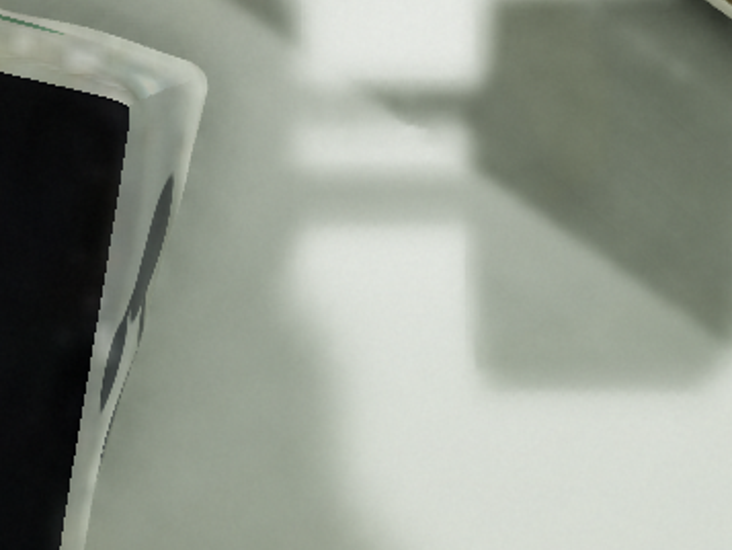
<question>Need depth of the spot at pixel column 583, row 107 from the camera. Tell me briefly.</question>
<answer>8.9 inches or so.</answer>
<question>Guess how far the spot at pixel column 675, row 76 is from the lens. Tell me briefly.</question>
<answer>It's about 8.9 inches away.</answer>
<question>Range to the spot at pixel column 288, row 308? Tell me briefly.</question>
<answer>Looks like 9.1 inches.</answer>
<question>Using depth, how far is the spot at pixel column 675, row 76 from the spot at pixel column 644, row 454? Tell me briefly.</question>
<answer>I'd say 2.6 inches.</answer>
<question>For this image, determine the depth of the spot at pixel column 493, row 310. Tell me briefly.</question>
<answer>It's 9.2 inches away.</answer>
